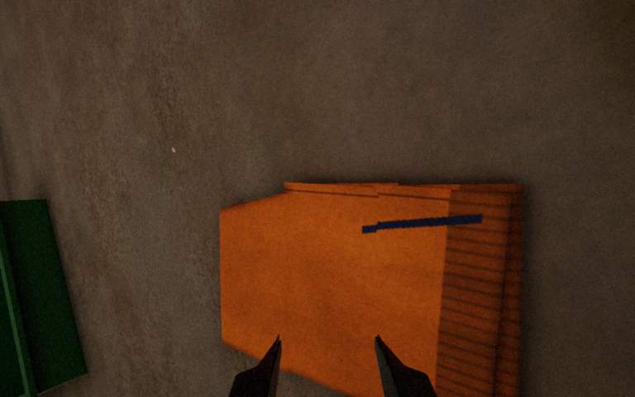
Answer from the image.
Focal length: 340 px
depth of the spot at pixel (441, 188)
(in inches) Approximately 8.1 inches
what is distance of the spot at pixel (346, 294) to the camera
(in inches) Approximately 9.5 inches
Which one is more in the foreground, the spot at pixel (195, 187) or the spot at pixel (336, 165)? The spot at pixel (336, 165)
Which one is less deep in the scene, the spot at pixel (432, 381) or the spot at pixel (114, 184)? The spot at pixel (432, 381)
